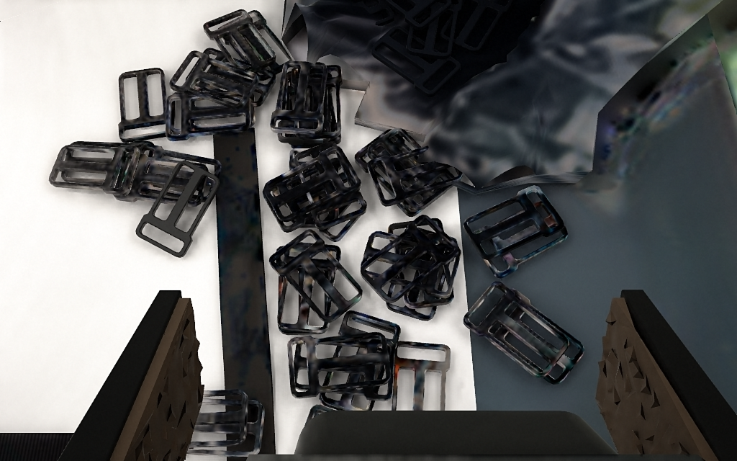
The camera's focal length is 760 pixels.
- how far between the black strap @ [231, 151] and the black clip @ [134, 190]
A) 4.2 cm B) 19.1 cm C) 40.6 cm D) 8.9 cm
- A
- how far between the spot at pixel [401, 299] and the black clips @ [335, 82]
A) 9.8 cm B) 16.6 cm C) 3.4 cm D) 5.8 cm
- A
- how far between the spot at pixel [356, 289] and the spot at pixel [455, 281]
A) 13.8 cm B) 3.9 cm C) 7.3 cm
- B
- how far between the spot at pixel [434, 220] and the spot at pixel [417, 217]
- 0.8 cm
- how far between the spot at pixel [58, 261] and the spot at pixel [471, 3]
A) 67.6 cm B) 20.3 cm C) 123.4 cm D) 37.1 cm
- B
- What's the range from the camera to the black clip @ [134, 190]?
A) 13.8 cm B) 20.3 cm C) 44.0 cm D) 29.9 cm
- D
